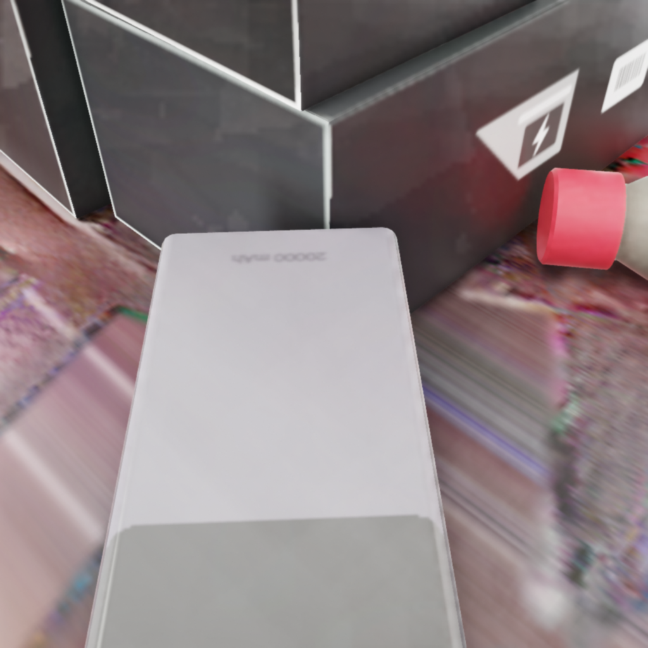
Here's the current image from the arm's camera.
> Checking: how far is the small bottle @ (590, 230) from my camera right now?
around 20.8cm
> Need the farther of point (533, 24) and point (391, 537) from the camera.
point (533, 24)
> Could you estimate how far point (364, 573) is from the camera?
around 10.6cm
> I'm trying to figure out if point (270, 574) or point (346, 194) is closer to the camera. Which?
point (270, 574)
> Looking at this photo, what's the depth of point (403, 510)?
around 11.4cm
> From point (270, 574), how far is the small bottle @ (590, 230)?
around 14.3cm
